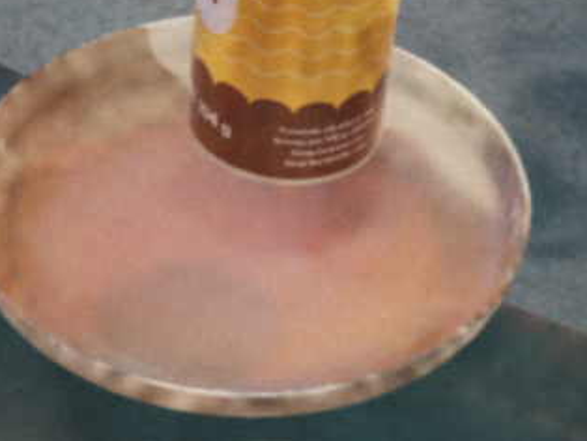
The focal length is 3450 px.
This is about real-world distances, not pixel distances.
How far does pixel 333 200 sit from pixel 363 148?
0.050 meters

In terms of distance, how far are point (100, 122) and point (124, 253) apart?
68mm

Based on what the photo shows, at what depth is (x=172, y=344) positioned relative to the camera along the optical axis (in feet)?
3.806

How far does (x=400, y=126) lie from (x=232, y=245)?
87mm

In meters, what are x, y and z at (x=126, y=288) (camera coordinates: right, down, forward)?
(-0.057, 0.023, 1.179)

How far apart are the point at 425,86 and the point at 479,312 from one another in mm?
125

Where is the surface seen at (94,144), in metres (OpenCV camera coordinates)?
(-0.071, -0.027, 1.232)

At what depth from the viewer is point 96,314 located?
3.835 feet

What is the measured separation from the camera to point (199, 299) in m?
1.176

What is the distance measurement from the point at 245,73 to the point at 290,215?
86 millimetres

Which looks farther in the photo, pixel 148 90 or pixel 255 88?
pixel 148 90

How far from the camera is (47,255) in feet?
3.902

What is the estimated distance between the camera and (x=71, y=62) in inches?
48.84

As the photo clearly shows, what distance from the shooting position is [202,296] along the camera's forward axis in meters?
1.178

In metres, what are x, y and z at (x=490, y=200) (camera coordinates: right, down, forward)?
(0.069, -0.007, 1.211)

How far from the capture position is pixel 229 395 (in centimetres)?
111.7

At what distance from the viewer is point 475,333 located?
3.796 feet

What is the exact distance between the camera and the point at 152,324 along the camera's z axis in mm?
1167

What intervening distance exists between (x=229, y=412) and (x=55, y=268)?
97 mm

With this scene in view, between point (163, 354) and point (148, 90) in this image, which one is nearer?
point (163, 354)
